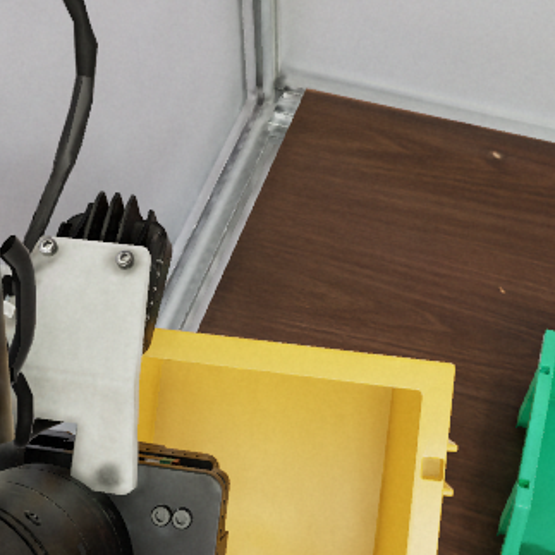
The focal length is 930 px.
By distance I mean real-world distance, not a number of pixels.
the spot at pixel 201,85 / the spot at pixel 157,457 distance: 25.0 inches
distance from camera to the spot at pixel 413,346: 30.1 inches
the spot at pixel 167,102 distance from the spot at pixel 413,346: 11.5 inches
